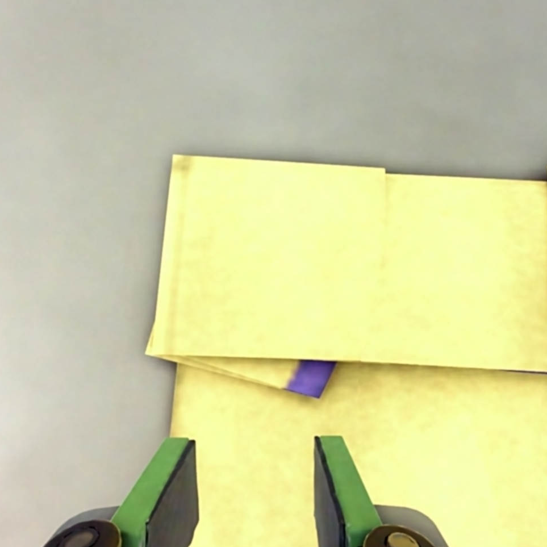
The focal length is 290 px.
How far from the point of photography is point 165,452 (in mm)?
79

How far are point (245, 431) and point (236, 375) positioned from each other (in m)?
0.03

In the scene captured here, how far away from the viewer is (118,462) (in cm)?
13.2

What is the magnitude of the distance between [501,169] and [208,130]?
5.78 inches

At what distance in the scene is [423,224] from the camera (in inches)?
4.98

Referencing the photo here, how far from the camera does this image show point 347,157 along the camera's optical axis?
0.15 m

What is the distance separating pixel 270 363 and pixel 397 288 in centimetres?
6.0

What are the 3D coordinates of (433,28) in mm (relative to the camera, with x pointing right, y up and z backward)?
(83, 127, -152)

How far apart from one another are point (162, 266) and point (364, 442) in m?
0.11

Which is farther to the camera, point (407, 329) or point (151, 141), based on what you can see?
point (151, 141)

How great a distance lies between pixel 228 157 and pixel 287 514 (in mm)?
164

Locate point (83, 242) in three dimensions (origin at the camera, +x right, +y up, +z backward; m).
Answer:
(-0.091, 0.015, -0.142)

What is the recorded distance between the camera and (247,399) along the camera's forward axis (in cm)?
13.0

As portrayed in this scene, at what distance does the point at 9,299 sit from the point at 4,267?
0.051 ft

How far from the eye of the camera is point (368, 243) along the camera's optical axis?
0.12 m

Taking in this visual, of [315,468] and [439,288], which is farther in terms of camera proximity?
[439,288]

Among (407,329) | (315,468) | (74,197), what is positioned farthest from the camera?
(74,197)

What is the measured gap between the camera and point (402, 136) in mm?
147

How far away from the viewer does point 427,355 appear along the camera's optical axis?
0.375 ft

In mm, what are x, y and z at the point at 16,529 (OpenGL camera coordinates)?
(-112, -112, -130)

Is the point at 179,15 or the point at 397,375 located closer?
the point at 397,375

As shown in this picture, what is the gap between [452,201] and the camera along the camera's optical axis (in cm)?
12.9

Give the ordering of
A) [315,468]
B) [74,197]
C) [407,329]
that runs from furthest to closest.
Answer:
1. [74,197]
2. [407,329]
3. [315,468]
